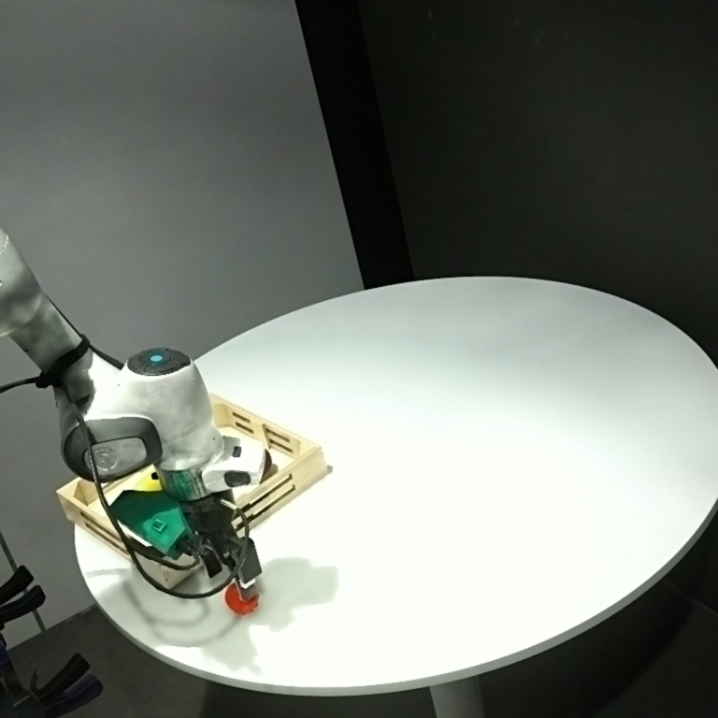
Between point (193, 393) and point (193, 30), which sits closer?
point (193, 393)

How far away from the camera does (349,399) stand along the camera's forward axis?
2.002 meters

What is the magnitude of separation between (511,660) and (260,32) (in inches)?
61.35

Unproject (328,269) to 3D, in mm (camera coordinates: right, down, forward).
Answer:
(-70, -207, 2858)

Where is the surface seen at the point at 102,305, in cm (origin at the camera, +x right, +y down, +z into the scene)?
(-54.0, -11.3, 259.4)

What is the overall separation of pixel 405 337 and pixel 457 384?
19.7 cm

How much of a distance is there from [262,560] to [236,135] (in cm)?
119.1

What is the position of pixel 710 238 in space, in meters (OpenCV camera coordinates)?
(0.560, -0.191, 1.959)

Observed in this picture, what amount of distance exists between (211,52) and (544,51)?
74.2 centimetres

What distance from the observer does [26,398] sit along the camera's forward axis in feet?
8.466

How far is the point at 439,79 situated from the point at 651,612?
1157 mm

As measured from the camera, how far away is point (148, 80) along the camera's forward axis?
2.470m

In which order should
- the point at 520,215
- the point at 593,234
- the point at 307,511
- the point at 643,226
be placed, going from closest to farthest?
1. the point at 307,511
2. the point at 643,226
3. the point at 593,234
4. the point at 520,215

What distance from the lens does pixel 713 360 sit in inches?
82.29

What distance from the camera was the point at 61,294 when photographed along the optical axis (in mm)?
2537

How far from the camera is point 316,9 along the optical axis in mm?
2610

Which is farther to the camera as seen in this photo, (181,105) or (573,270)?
(181,105)

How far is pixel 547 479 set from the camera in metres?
1.719

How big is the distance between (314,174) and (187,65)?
1.296 ft

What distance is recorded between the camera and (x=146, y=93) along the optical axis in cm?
247.8

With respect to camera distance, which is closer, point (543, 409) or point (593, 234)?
point (543, 409)

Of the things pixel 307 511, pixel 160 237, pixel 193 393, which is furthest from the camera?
pixel 160 237

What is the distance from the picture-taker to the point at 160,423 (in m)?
1.413
